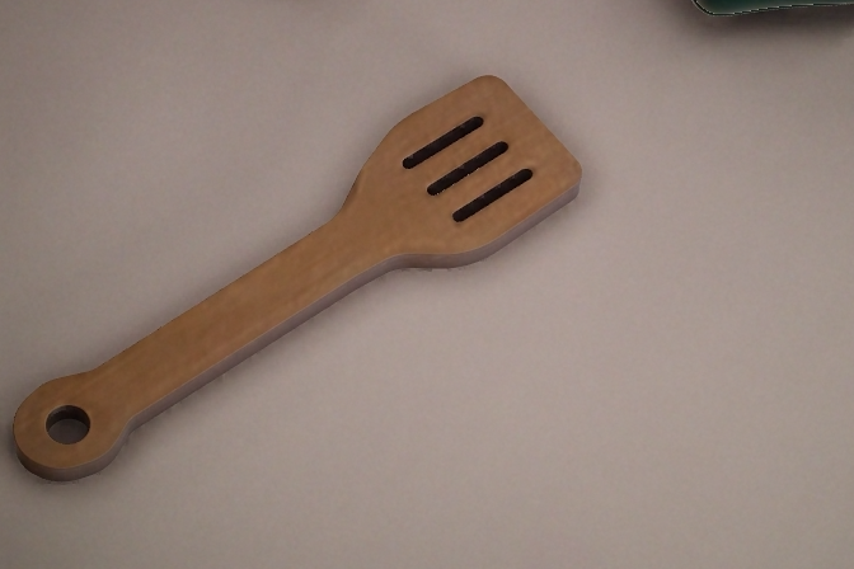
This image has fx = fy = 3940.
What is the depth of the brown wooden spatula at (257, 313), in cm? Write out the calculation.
Actual size ≈ 14.7 cm
Edges: (25, 468), (543, 123)
Size in the image = √((543 − 25)² + (468 − 123)²) = 622 px
Depth = focal length × actual size ÷ size in the image = 3940 × 14.7 ÷ 622 = 93.1 cm
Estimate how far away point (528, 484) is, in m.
0.88
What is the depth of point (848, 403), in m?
0.89
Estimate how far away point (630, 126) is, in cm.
92.5
